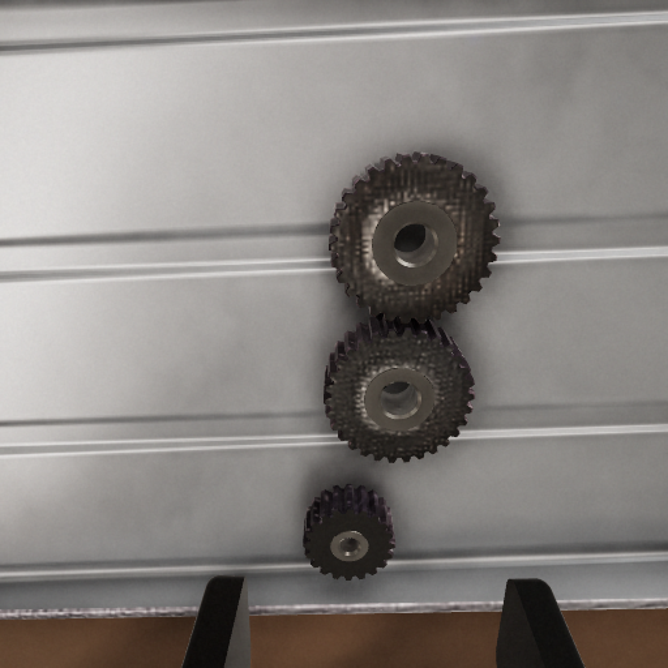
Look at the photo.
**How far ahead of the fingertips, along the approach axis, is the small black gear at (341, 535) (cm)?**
Looks like 3.0 centimetres.

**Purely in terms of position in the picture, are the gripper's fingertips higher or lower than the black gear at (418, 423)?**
In the picture, the gripper's fingertips appear lower than the black gear at (418, 423).

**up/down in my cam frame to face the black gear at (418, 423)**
Camera frame says up.

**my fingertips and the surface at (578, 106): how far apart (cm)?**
It measures 10.1 centimetres.

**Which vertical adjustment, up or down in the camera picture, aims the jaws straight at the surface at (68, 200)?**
I'd say up.

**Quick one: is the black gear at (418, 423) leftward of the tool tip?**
No

